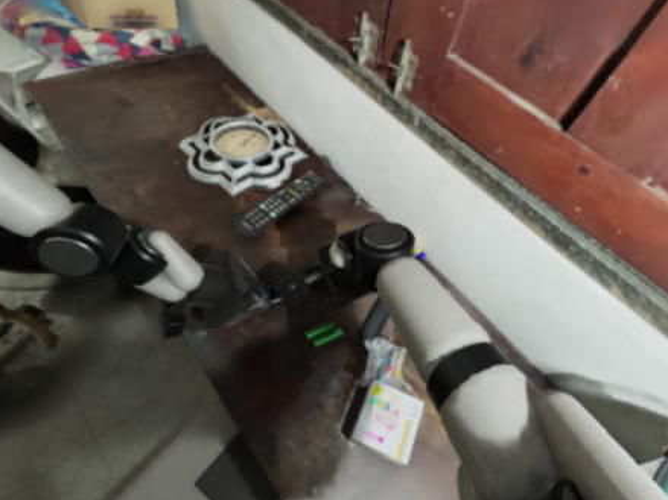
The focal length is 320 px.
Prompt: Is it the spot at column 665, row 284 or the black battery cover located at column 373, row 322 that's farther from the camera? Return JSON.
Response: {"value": "black battery cover located at column 373, row 322"}

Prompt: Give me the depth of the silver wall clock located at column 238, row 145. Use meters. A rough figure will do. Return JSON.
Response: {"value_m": 0.77}

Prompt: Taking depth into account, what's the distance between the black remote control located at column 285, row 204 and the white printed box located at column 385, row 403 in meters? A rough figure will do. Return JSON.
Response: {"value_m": 0.41}

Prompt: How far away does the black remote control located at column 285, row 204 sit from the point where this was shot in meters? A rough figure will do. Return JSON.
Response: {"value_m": 0.67}

